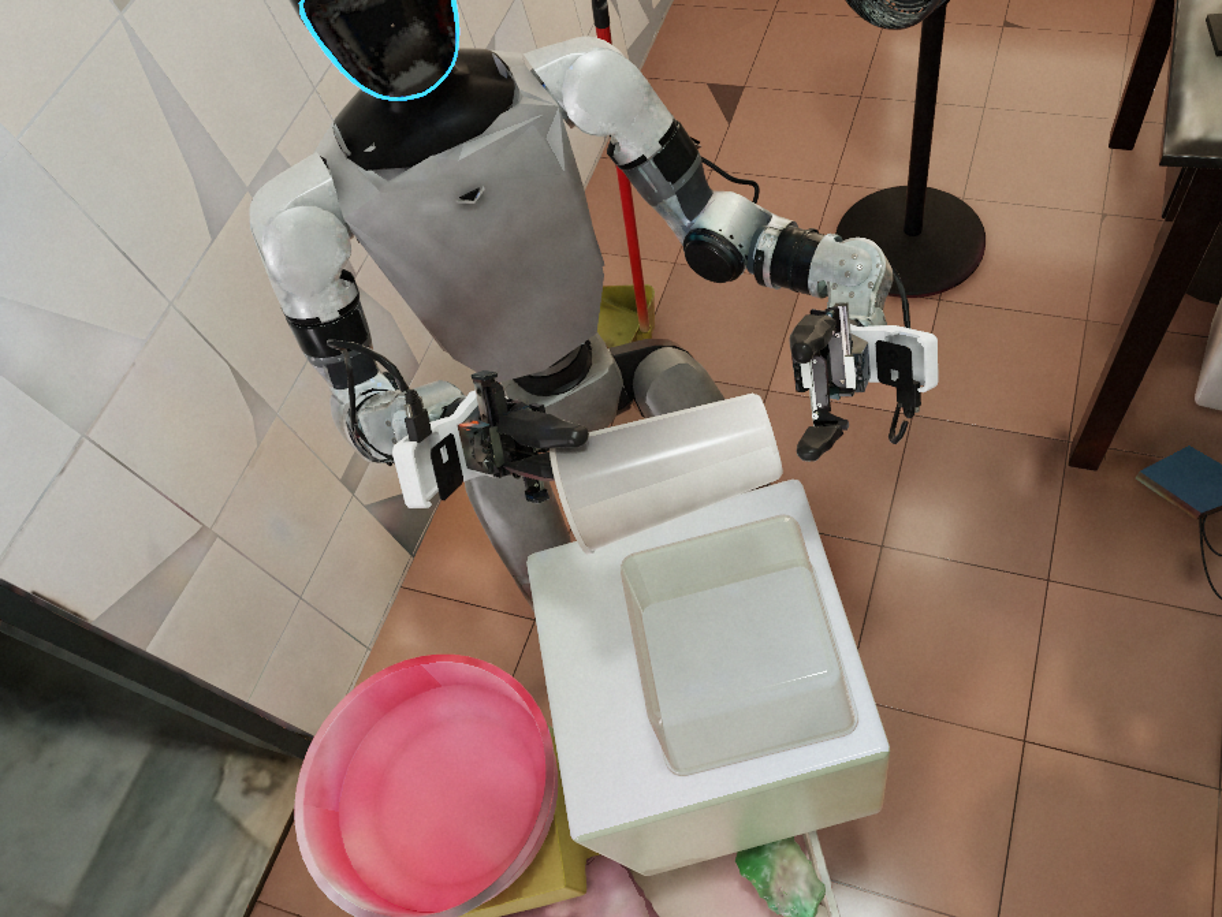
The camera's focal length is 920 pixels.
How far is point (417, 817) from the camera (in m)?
1.048
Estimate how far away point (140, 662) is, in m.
1.247
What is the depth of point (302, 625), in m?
1.552
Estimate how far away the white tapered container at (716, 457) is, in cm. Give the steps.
Real size: about 15.3 cm
Endpoints: (561, 504), (769, 421)
Size in pixels = sqrt((769 - 561)^2 + (504 - 421)^2) = 224 px
Distance from the camera = focal length * real size / size in pixels = 920 * 15.3 / 224 = 62.8 cm
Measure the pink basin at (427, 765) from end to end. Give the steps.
Real size: about 28.6 cm
Endpoints: (303, 860), (546, 721)
Size in pixels = sqrt((546 - 303)^2 + (860 - 721)^2) = 280 px
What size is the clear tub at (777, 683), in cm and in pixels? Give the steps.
Real size: about 21.1 cm
Endpoints: (705, 534), (763, 757)
Size in pixels = sqrt((763 - 705)^2 + (757 - 534)^2) = 230 px
